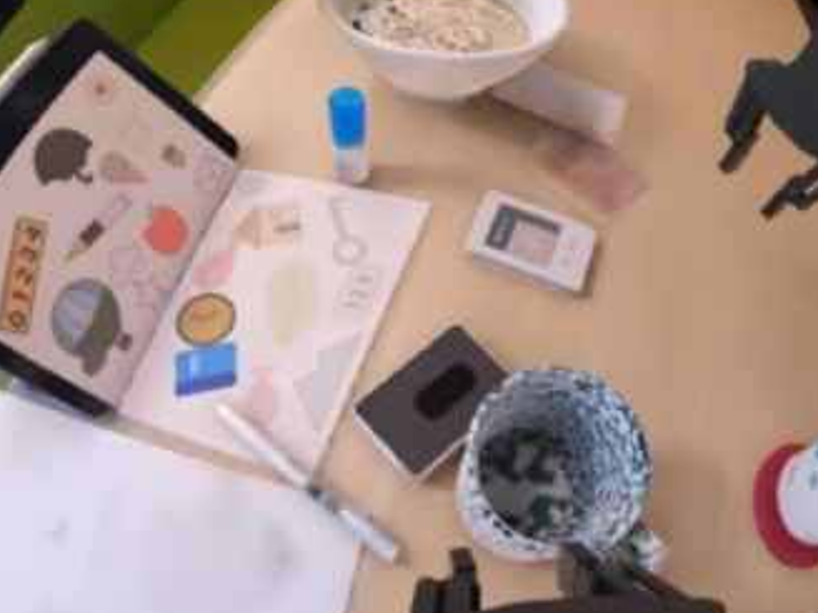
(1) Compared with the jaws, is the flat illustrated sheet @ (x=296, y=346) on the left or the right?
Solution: left
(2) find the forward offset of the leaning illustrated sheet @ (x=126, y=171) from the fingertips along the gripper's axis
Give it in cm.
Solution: About 16.6 centimeters along the axis.
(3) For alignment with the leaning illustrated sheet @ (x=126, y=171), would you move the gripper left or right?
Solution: Looks like left.
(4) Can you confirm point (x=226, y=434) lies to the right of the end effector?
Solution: no
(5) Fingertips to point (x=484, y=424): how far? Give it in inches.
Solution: That's about 3.1 inches.
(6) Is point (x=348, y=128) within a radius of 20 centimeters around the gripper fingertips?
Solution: no
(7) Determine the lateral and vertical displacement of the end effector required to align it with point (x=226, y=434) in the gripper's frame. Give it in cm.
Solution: It's 14.9 centimeters to the left and 2.8 centimeters up.
